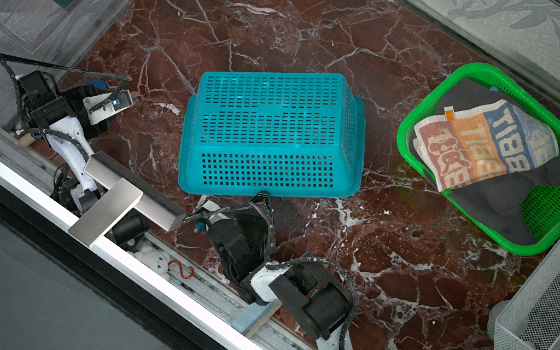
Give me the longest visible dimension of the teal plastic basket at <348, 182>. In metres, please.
0.36 meters.
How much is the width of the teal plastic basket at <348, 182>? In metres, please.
0.25 meters.
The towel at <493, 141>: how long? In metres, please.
0.25 meters.
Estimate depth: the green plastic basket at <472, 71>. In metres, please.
3.80 meters.
